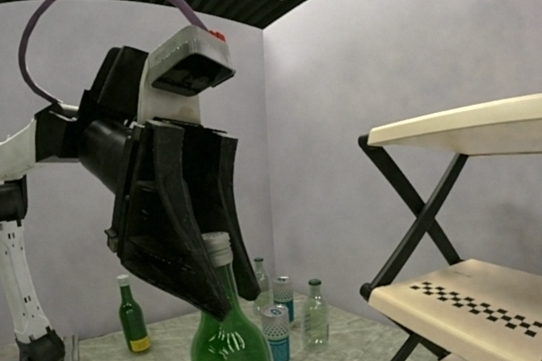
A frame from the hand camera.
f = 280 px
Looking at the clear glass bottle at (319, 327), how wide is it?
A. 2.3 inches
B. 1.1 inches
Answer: A
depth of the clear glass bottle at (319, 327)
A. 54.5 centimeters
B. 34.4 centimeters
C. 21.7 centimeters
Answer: A
